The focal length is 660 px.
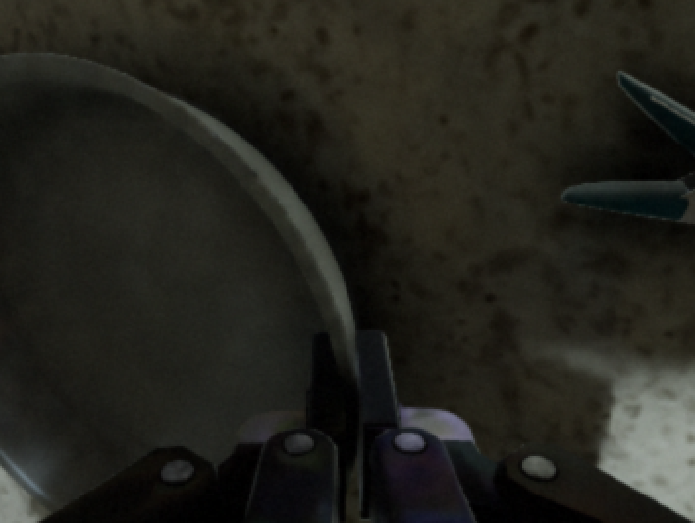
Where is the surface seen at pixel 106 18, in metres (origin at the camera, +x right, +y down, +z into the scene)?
(-0.057, -0.057, 0.156)

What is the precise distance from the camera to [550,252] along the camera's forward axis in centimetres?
14.1

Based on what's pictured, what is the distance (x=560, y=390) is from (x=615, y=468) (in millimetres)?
24

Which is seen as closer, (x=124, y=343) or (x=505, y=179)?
(x=505, y=179)

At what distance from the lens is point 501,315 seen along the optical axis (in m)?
0.150

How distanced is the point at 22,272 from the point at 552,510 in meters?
0.159

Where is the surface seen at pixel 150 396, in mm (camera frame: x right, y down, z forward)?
(-56, 39, 184)

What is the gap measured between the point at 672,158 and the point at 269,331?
9.3cm

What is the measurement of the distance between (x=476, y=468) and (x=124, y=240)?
0.106 metres

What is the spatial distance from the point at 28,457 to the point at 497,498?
14.9 cm

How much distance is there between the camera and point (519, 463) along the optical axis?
0.321ft

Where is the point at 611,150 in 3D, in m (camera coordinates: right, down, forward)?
(0.051, -0.021, 0.130)

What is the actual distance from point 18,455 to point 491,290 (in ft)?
0.474

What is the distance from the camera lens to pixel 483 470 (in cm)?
10.5

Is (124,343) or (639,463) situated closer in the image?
(639,463)

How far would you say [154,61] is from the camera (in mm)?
156

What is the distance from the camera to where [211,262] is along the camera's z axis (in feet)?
0.517

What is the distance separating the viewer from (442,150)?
0.462ft

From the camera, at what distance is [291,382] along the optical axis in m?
0.161

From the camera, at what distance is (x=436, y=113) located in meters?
0.138

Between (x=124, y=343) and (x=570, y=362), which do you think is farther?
(x=124, y=343)
